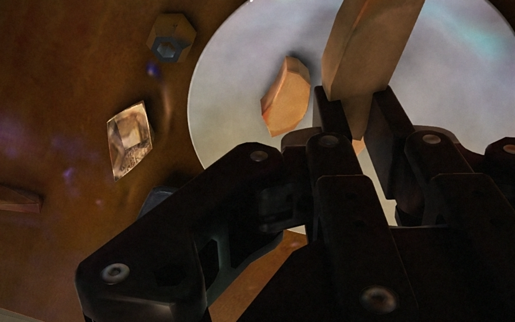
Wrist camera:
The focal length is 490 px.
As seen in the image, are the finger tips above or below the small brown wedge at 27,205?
In the image, the finger tips are above the small brown wedge at 27,205.
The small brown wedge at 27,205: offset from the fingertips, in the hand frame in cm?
That's 22.7 cm left, 17.7 cm down and 18.3 cm forward.
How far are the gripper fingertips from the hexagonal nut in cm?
Estimated at 16.1 cm.
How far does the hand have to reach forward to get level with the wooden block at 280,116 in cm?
Around 13.8 cm forward.
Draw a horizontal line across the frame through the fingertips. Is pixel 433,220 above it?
No.
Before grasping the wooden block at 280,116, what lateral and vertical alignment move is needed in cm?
1.7 cm left and 7.0 cm down, roughly.
